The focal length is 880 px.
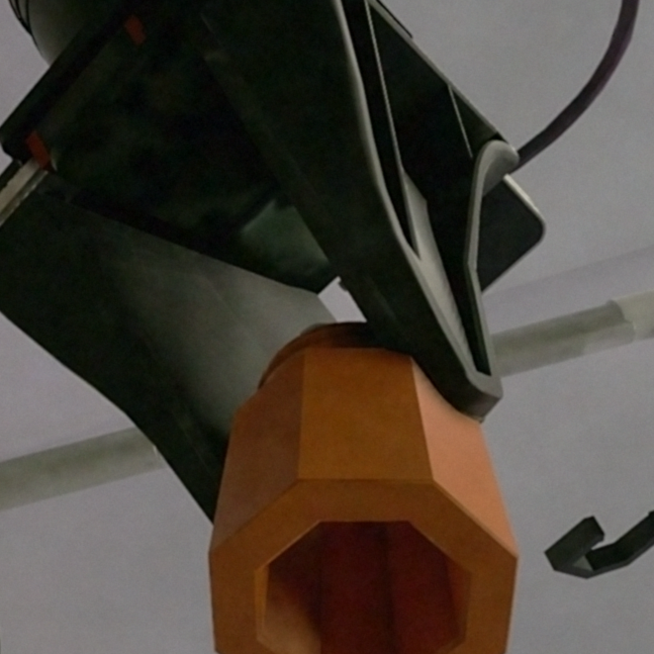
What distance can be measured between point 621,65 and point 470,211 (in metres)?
0.745

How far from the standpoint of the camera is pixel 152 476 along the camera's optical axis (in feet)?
2.680

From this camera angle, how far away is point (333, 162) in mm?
124

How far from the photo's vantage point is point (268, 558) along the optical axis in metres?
0.092

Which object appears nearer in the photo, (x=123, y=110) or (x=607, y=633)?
(x=123, y=110)

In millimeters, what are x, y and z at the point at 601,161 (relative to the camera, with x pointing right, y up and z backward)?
(277, 167, -893)

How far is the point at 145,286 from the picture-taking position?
0.503ft

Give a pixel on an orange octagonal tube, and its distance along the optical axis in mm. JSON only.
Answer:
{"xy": [387, 517], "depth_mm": 90}

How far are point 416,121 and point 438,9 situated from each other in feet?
1.928

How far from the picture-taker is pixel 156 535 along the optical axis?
30.25 inches

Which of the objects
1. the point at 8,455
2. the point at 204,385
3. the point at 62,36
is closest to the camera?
the point at 204,385

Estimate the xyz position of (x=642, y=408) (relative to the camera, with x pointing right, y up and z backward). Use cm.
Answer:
(29.8, -7.7, -82.6)

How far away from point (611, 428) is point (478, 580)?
76.3cm

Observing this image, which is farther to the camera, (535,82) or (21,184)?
(535,82)

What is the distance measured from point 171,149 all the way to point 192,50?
0.022 metres

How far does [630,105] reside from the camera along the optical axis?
0.860m

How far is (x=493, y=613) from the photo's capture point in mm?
95

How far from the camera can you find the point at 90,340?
5.61 inches
